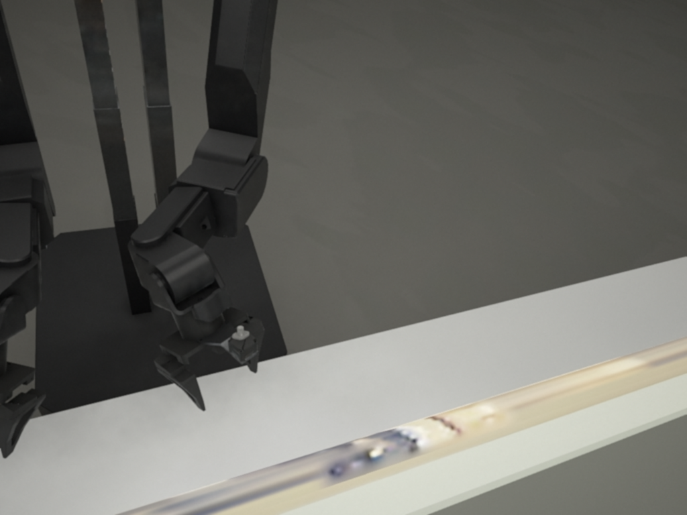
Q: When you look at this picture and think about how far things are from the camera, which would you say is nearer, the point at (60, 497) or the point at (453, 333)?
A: the point at (60, 497)
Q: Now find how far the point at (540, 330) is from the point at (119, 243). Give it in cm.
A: 93.2 cm
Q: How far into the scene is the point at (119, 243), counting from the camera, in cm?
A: 128.4 cm
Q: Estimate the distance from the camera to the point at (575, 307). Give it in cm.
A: 108.8 cm
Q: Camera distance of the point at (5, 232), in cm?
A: 67.6 cm
